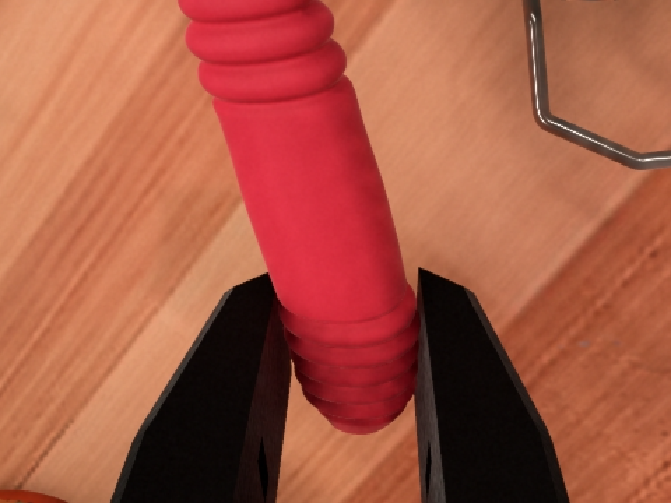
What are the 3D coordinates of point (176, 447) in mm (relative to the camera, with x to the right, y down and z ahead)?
(-18, 23, 73)

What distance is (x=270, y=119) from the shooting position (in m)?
0.073

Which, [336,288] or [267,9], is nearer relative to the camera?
[267,9]

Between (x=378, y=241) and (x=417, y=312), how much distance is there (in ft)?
0.066

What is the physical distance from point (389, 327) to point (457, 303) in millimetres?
11

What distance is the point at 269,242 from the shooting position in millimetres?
86

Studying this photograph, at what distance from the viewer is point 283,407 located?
0.349 ft

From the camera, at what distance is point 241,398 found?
0.079 meters

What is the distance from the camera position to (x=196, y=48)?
71 mm

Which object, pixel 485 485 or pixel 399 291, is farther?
pixel 399 291

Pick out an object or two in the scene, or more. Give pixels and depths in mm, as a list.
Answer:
- metal pot [640, 161]: 94 mm
- spoon [336, 292]: 87 mm

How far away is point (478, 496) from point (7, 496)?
5.21 inches

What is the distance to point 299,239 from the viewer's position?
0.270ft

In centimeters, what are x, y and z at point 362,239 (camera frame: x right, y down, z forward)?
(0.4, -0.2, 8.2)

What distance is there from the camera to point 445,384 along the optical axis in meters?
0.079

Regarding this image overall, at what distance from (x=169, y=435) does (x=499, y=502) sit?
3.9cm

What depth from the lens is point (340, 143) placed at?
75 millimetres
